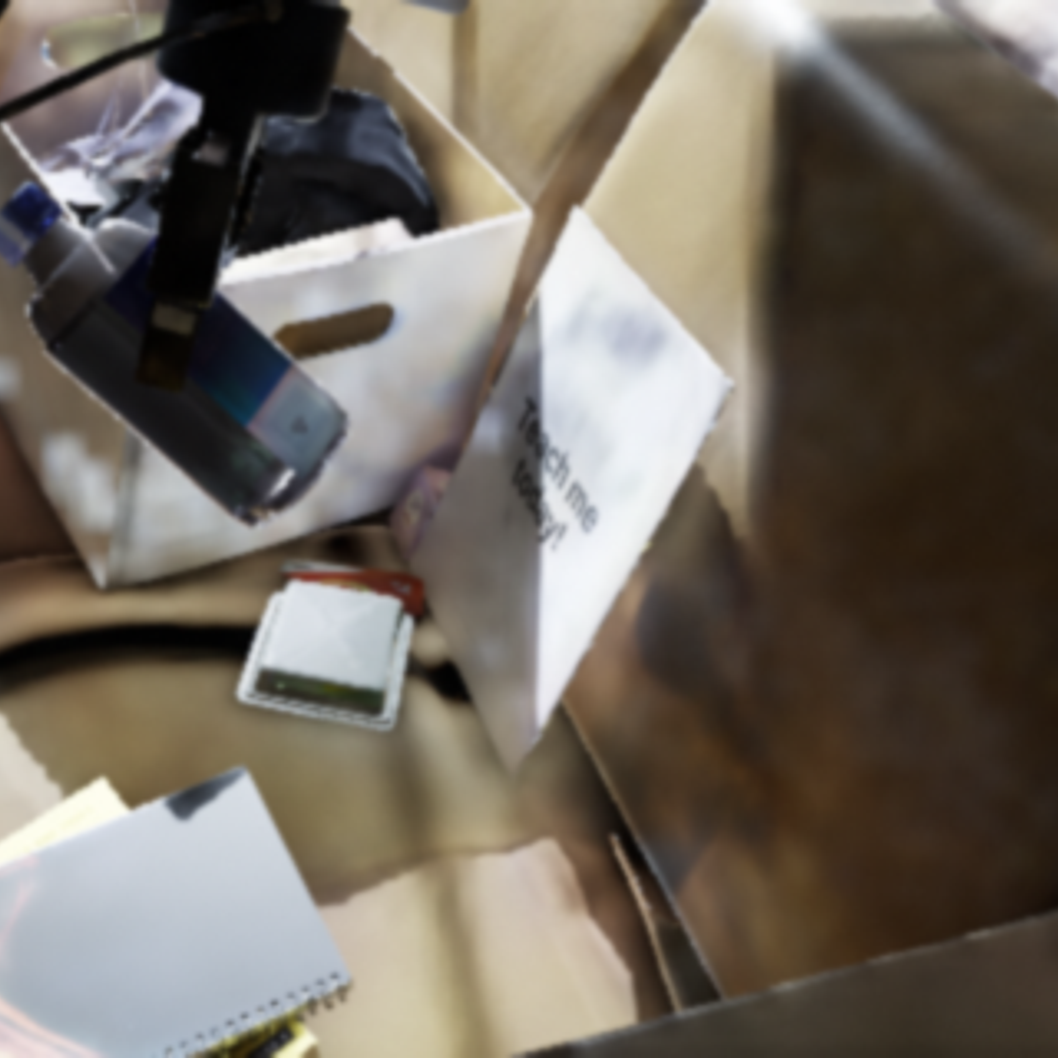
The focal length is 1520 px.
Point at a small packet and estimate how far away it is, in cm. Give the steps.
Pixel: (362, 643)
Endpoints: (261, 623), (406, 654)
Size in the image = √((406 − 261)² + (654 − 623)²) = 148 px
Actual size ≈ 10.3 cm
Depth = focal length × actual size / size in the image = 1520 × 10.3 / 148 = 105.8 cm
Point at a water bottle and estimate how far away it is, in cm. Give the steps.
Pixel: (219, 444)
Endpoints: (40, 236), (313, 488)
Size in the image = √((313 − 40)² + (488 − 236)²) = 372 px
Actual size ≈ 16.1 cm
Depth = focal length × actual size / size in the image = 1520 × 16.1 / 372 = 65.8 cm
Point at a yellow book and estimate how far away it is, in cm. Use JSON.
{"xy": [97, 811], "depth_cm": 87.8}
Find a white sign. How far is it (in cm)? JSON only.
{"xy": [557, 431], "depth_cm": 100.8}
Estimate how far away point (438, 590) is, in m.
1.12
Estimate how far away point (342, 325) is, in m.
1.03
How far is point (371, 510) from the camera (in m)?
1.20
